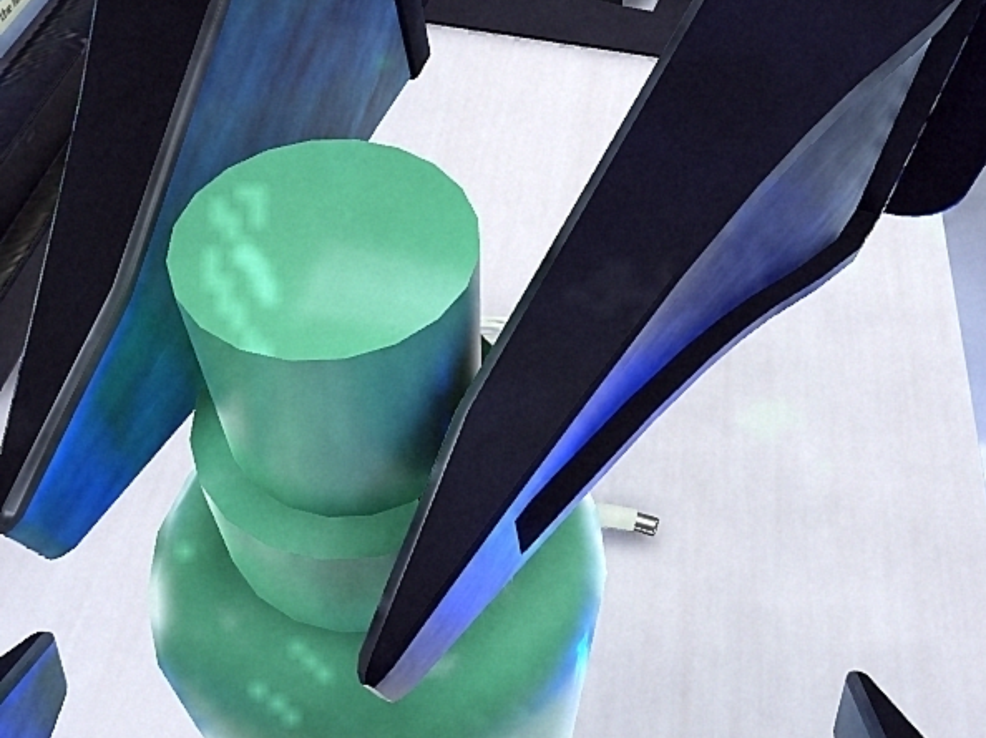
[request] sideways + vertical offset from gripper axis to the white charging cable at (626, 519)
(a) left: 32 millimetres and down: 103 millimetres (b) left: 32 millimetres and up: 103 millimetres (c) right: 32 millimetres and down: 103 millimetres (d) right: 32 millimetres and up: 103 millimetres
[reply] c
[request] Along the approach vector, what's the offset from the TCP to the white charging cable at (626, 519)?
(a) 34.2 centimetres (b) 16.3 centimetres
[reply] b
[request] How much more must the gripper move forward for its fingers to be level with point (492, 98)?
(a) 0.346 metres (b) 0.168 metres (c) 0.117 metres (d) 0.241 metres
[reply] a
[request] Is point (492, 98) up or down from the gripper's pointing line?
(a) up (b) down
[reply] b
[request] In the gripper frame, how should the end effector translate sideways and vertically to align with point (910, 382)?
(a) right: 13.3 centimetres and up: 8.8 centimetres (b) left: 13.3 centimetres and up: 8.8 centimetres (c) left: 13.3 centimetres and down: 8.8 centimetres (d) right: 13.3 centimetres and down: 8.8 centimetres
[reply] d
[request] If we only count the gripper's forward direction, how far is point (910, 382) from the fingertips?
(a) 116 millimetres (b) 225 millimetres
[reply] b
